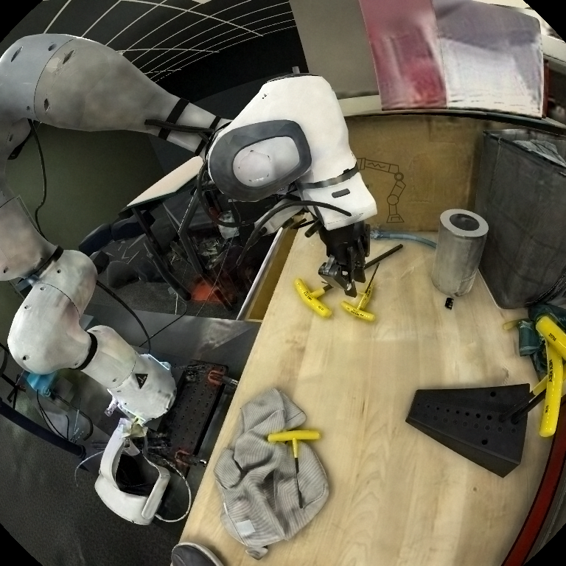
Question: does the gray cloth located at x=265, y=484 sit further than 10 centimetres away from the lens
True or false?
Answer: True.

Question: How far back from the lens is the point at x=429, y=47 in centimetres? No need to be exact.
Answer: Approximately 30 centimetres.

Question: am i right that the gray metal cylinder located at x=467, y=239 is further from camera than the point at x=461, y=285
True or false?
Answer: False.

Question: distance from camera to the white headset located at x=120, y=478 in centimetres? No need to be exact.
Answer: Approximately 37 centimetres.

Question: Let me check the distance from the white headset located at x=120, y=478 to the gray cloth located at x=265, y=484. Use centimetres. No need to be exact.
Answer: Approximately 37 centimetres.

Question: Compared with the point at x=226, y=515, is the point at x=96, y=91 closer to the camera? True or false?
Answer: True.

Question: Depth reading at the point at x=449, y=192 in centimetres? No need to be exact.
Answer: Approximately 52 centimetres.

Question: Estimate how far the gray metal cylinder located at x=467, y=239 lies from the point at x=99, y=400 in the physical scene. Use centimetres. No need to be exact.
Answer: Approximately 102 centimetres.

